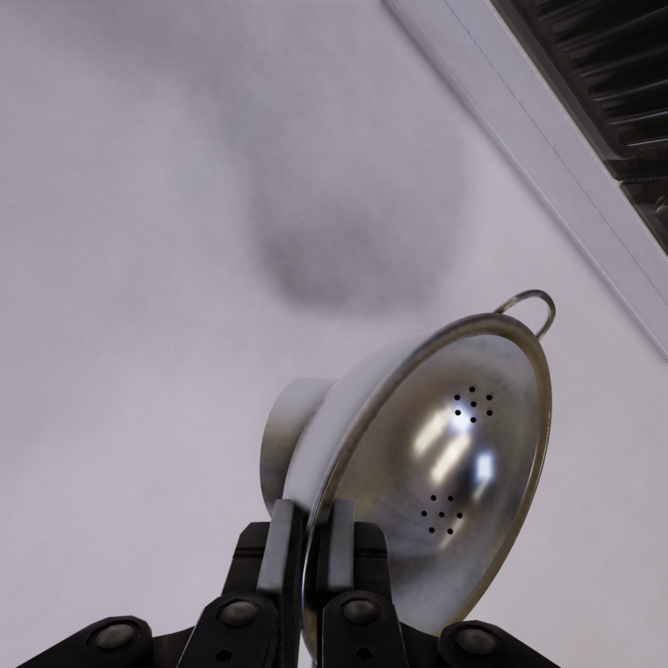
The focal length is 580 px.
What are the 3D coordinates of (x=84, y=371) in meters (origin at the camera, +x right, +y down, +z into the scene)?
(-0.092, 0.014, 0.216)

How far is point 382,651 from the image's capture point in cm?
8.5

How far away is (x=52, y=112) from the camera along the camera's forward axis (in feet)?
0.652

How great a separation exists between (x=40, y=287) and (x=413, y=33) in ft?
0.581

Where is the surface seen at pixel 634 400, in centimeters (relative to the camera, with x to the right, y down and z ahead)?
(17.1, 3.8, 33.3)

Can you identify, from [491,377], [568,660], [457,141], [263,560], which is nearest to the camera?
[263,560]

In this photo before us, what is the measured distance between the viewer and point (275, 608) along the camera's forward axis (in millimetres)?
93

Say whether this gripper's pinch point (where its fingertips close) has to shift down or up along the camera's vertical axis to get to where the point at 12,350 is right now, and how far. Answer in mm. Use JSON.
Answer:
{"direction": "up", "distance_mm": 43}

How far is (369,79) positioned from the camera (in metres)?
0.241

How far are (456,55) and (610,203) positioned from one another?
0.297 feet

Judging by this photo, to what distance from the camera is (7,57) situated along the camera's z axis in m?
0.191

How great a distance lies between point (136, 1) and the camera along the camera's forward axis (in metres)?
0.203

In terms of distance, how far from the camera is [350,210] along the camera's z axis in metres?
0.247

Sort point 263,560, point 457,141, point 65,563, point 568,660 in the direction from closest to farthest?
point 263,560 < point 65,563 < point 457,141 < point 568,660

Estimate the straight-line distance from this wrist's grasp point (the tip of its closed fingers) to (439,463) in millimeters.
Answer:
70

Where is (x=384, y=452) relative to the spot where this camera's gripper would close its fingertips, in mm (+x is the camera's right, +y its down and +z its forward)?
(21, -11, 49)

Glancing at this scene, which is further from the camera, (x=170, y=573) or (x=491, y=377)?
(x=170, y=573)

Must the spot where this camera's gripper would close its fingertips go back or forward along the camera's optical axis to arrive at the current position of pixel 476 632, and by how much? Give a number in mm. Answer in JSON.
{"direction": "back", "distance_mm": 52}

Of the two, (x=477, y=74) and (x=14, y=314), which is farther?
(x=477, y=74)

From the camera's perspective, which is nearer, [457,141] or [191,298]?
[191,298]

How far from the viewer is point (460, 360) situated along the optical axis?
17.8 centimetres

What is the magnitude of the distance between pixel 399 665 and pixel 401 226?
20.0 centimetres

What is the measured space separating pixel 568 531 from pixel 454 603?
18.2 cm

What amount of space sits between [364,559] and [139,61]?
184 mm

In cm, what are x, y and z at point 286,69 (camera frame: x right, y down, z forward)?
(-1.8, -10.3, 22.7)

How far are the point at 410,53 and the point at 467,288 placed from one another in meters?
0.106

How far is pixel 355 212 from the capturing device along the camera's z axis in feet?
0.813
